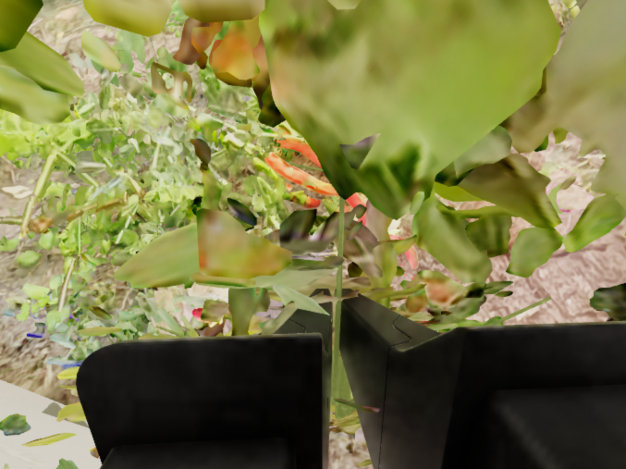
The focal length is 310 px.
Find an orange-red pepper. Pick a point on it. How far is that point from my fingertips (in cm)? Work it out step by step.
Where the fingertips would meet: at (329, 302), depth ≈ 11.2 cm
Orange-red pepper: at (300, 176), depth ≈ 41.2 cm
Ahead = object depth − fingertip depth = 41.2 − 11.2 = 30.0 cm
Right of the fingertips ≈ -2.2 cm
Down from the fingertips ≈ -13.2 cm
Total distance = √(ahead² + right² + down²) = √(30.0² + (-2.2)² + (-13.2)²) = 32.8 cm
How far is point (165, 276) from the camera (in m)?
0.07
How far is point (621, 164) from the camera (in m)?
0.06
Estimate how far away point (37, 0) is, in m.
0.03
